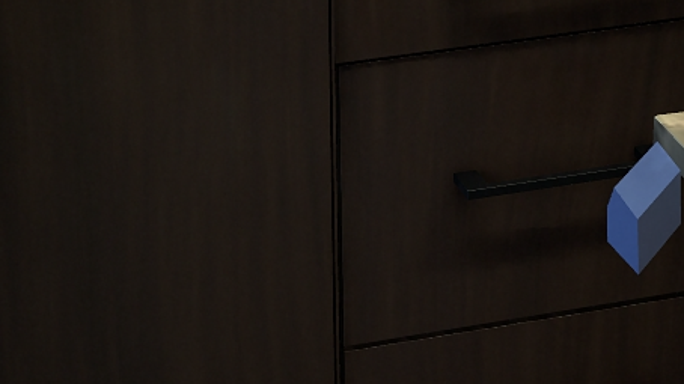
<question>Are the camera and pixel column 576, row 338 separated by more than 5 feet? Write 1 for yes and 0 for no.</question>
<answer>1</answer>
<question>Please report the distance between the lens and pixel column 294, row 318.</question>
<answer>8.4 feet</answer>
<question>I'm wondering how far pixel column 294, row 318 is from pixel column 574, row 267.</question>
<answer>1.0 feet</answer>
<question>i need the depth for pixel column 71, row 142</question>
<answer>7.9 feet</answer>
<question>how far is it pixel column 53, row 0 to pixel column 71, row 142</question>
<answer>0.5 feet</answer>
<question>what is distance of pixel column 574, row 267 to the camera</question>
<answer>8.6 feet</answer>
